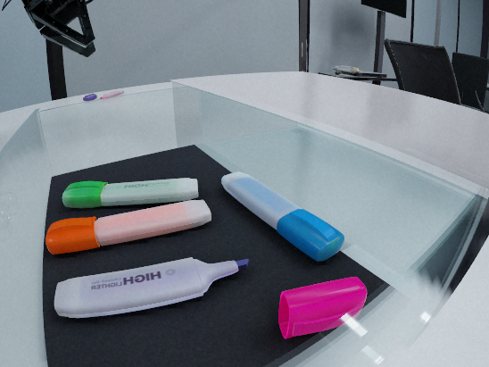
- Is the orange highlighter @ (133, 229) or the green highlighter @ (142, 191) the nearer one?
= orange highlighter
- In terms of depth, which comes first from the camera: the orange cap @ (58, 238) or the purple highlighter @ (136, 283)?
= purple highlighter
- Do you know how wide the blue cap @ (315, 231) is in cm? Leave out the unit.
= 2.3
